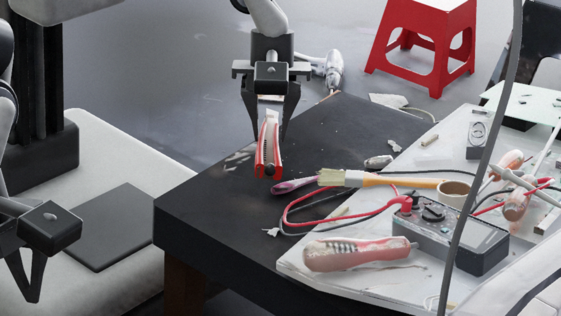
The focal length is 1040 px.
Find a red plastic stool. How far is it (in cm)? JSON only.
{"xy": [459, 13], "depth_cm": 253.8}
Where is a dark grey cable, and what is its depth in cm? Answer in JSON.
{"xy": [470, 197], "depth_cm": 80.1}
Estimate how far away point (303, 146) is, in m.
1.508
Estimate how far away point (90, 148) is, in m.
1.830
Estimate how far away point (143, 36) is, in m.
2.715
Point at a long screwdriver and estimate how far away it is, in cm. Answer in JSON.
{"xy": [517, 209], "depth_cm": 120.6}
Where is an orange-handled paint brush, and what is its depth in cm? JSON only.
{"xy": [326, 176], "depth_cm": 137.7}
